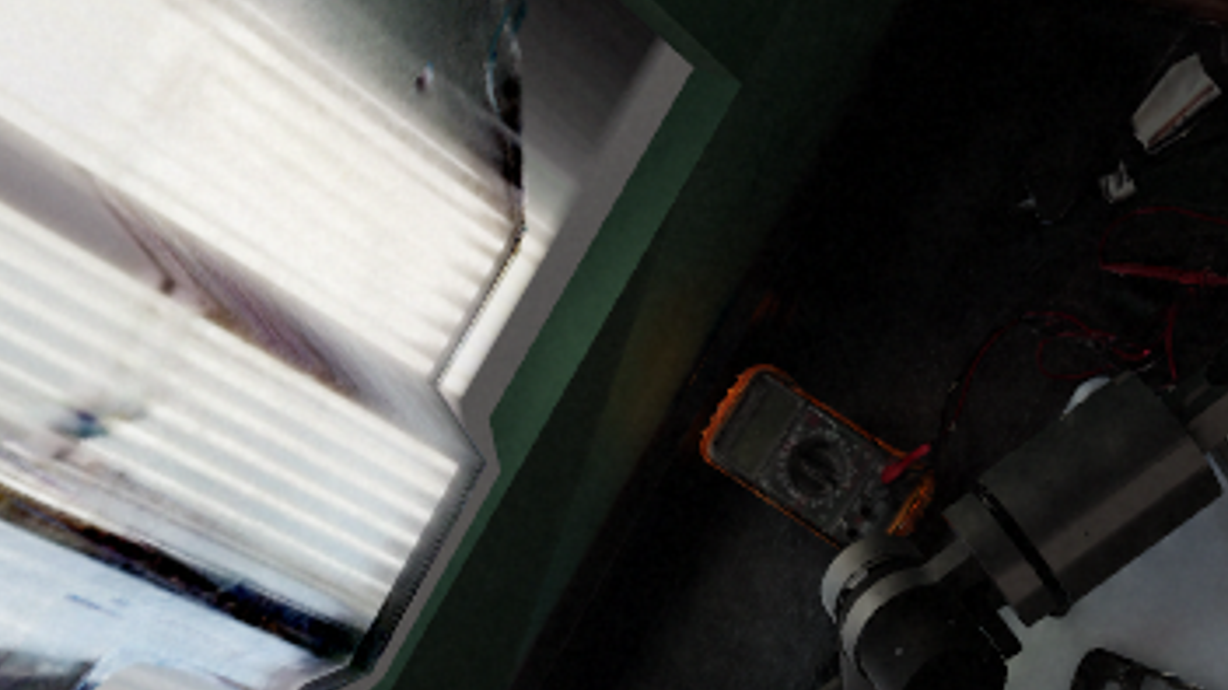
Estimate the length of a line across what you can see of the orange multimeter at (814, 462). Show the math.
Real size ~ 17.7 cm
Opposite edges: (724, 402), (912, 528)
Size in pixels = sqrt((912 - 724)**2 + (528 - 402)**2) = 226 px
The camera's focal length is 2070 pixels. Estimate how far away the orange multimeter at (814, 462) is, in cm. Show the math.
Depth = focal length * real size / size in pixels = 2070 * 17.7 / 226 = 162.1 cm
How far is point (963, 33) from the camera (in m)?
1.786
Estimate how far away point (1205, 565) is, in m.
1.489
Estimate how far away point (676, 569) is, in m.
1.743
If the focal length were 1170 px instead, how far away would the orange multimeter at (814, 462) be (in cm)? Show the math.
Depth = focal length * real size / size in pixels = 1170 * 17.7 / 226 = 91.6 cm
